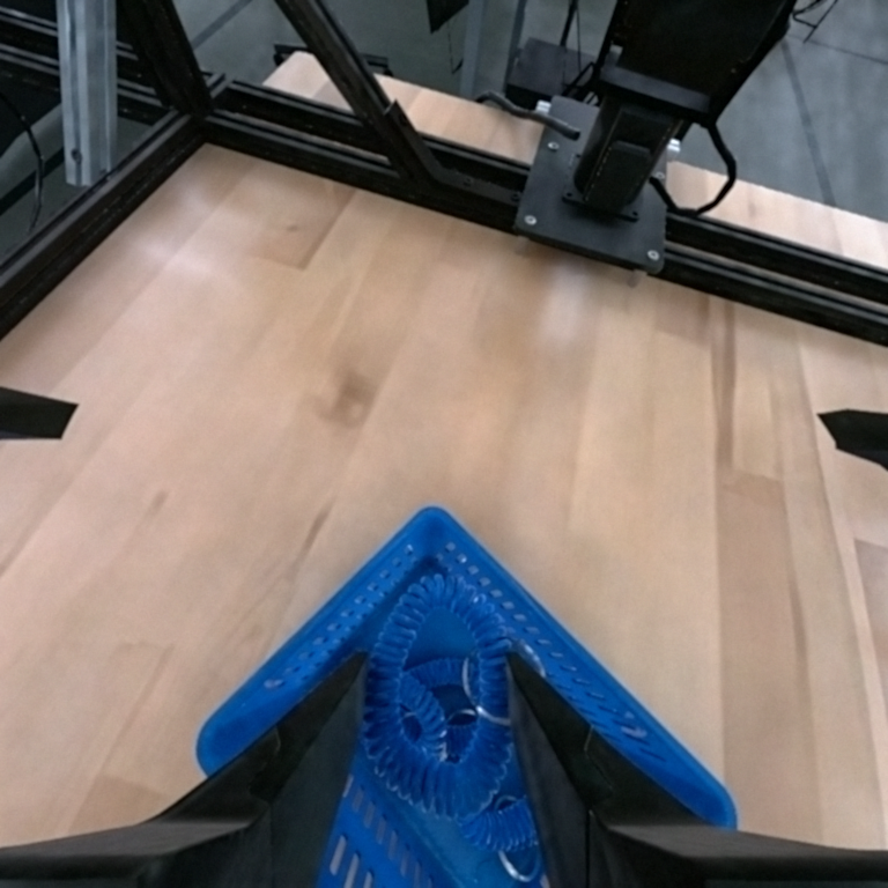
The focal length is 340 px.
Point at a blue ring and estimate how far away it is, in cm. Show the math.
Position in the image: (474, 783)
Endpoints: (372, 667), (509, 723)
Apparent span = sqrt((509 - 372)^2 + (723 - 667)^2) = 148 px
True span: about 4.1 cm
Distance = focal length * true span / apparent span = 340 * 4.1 / 148 = 9.4 cm
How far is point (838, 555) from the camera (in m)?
0.220
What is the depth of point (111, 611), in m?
0.170
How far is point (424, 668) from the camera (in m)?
0.163
